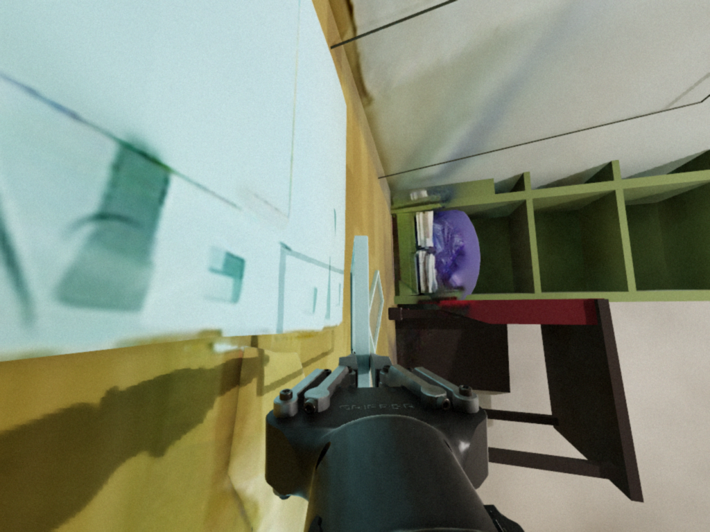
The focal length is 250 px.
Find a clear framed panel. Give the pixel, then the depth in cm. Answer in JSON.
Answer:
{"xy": [361, 305], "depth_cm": 21.4}

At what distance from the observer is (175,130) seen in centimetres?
14.8

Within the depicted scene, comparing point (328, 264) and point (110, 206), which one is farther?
point (328, 264)

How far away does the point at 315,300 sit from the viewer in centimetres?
32.0

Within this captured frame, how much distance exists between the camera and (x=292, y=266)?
0.889ft

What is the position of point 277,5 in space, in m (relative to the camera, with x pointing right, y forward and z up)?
(-0.082, 0.268, 0.275)

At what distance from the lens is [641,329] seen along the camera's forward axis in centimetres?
138.4

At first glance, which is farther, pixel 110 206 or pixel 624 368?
pixel 624 368

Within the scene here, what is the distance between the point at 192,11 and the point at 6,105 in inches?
5.27

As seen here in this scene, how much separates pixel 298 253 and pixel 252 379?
0.132 meters

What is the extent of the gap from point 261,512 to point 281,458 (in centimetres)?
20.5

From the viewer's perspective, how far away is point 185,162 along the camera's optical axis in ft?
0.504

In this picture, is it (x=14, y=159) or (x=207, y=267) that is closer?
(x=14, y=159)

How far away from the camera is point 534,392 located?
4.814 feet

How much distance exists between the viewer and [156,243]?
0.441ft

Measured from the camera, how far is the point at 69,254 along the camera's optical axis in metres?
0.101

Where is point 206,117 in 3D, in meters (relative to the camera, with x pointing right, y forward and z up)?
(-0.100, 0.171, 0.100)

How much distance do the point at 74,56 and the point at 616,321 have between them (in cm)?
209.3
